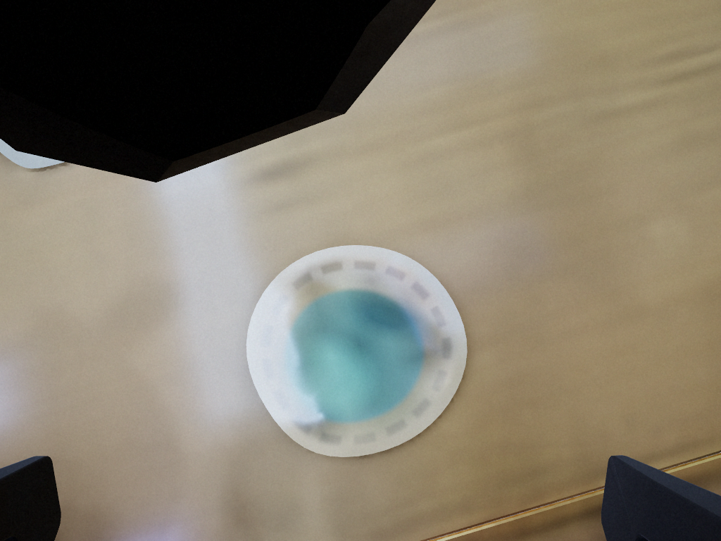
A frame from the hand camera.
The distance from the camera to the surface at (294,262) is 207 mm.
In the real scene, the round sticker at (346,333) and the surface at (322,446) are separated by 33 mm, point to point.
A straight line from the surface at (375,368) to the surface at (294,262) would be 40 mm long.
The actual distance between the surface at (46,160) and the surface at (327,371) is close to 107 mm.
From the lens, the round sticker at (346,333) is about 204 mm away.
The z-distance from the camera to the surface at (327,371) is 202 mm.
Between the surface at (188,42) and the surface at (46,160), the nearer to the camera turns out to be the surface at (188,42).
